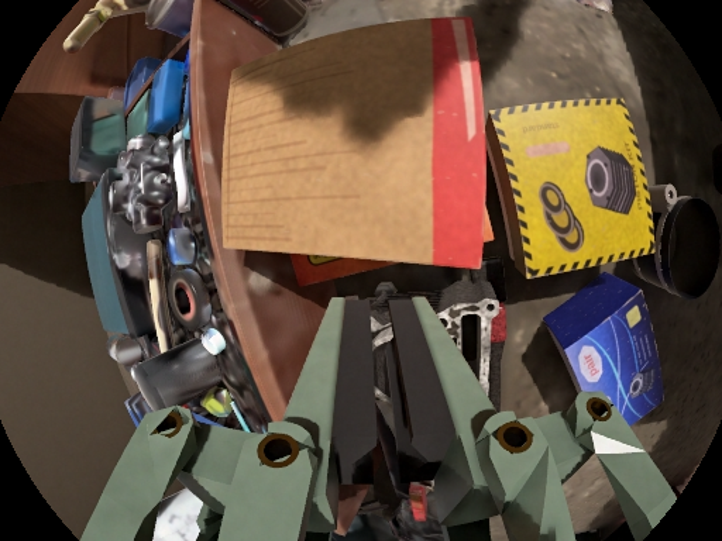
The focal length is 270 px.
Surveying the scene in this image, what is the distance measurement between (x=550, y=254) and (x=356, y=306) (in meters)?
0.155

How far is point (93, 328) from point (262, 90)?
133.6 centimetres

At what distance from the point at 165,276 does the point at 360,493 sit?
0.378 metres

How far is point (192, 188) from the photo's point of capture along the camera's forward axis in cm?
23.9

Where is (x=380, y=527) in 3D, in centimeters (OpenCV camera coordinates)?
(3.8, 51.3, 36.1)

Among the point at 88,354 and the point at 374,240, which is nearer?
the point at 374,240

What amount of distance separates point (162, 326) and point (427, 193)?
0.304 metres

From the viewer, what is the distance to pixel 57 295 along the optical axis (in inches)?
23.09

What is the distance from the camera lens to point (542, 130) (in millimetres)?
139

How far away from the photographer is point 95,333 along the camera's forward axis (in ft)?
2.473

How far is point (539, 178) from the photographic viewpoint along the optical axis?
0.487 feet

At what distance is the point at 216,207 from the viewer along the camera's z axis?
0.561 feet

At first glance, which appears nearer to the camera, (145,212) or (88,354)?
(145,212)

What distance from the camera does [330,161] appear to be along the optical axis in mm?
121

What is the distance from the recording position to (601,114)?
11.6 centimetres

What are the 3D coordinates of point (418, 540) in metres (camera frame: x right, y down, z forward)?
(0.090, 0.427, 0.265)

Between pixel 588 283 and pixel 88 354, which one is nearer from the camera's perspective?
pixel 588 283
